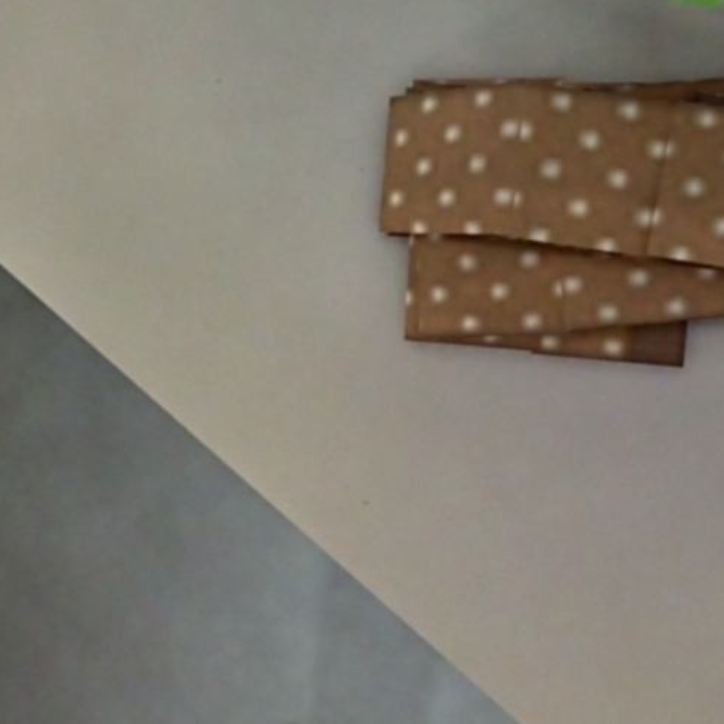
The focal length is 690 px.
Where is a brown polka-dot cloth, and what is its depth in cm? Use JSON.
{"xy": [612, 217], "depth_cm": 36.6}
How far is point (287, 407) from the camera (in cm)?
43.9
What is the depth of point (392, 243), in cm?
42.7
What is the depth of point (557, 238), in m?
0.369
